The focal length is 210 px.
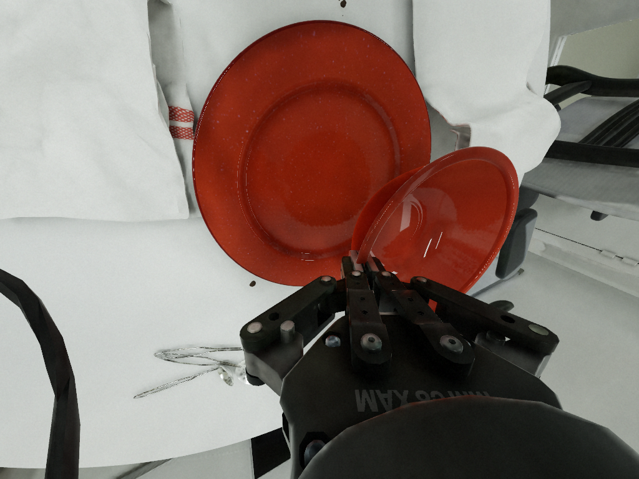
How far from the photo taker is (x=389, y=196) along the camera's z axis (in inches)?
5.70

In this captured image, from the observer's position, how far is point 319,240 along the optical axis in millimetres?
271

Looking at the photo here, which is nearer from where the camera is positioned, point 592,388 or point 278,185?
point 278,185

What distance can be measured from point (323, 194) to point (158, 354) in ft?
0.99

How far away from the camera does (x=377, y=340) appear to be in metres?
0.07

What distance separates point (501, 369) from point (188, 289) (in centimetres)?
28.4

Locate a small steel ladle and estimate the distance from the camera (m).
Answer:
(222, 372), 0.334 m

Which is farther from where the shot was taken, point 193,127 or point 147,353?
point 147,353

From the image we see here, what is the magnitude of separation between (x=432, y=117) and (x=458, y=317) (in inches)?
10.52

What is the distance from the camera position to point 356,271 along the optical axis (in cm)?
12.3

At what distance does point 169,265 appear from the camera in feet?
0.76

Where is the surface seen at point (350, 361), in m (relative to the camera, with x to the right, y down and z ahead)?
(0.011, 0.042, 0.071)

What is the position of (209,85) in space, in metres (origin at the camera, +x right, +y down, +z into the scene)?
(-0.091, -0.129, 0.175)

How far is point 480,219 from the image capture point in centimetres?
20.6

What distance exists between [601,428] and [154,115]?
228 millimetres

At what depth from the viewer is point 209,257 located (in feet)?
0.80

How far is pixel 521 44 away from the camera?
22.1cm

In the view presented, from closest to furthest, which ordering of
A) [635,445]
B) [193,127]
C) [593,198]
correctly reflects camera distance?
[193,127] → [593,198] → [635,445]
